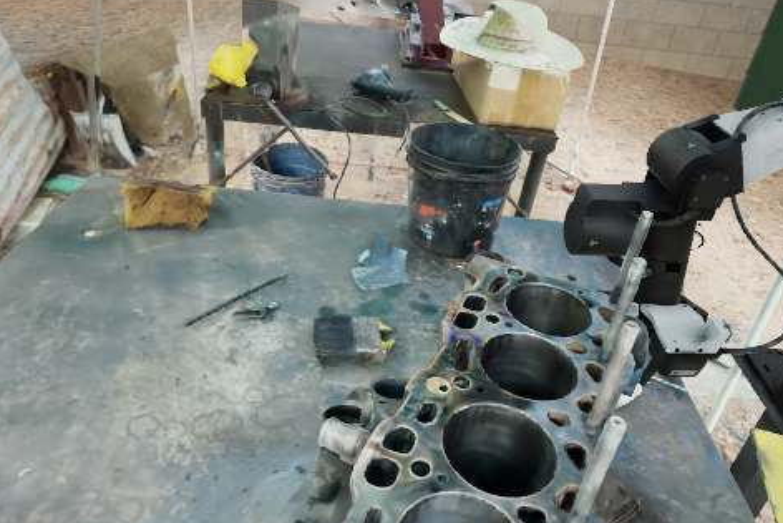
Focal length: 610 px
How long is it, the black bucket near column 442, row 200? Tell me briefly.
It's about 0.8 feet long.
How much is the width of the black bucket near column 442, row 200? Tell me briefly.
About 0.5 feet across.
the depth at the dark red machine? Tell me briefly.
I'd estimate 6.7 feet.
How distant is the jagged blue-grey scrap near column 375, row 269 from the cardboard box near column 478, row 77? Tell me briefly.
Straight line: 2.9 feet.
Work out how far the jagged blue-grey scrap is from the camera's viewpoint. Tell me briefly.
Roughly 3.2 feet from the viewpoint.
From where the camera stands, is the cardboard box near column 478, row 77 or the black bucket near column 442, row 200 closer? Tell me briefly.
It looks like the black bucket is nearer.
